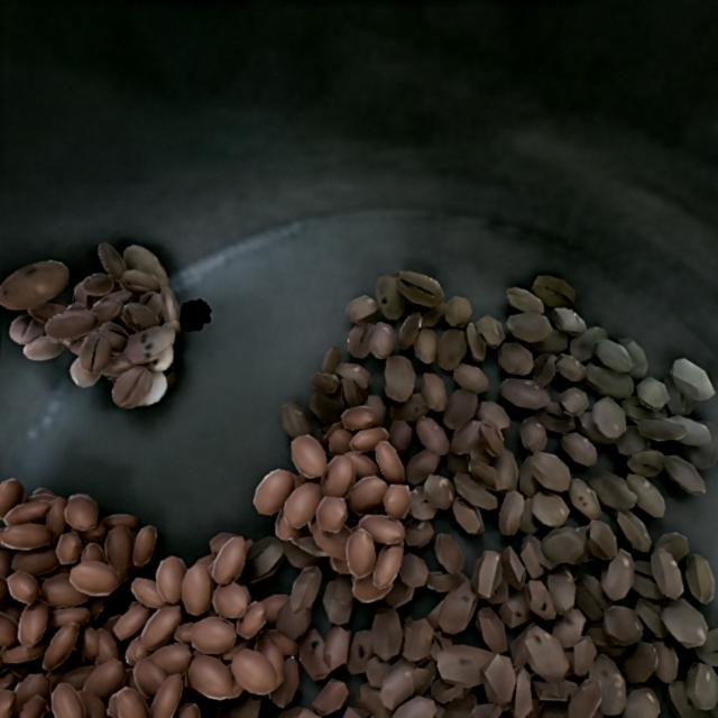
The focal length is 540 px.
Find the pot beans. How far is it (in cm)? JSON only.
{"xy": [484, 440], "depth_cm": 11.8}
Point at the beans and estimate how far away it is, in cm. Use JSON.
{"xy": [30, 533], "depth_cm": 11.2}
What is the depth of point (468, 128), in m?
0.132
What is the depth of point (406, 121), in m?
0.133
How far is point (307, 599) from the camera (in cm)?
11.8
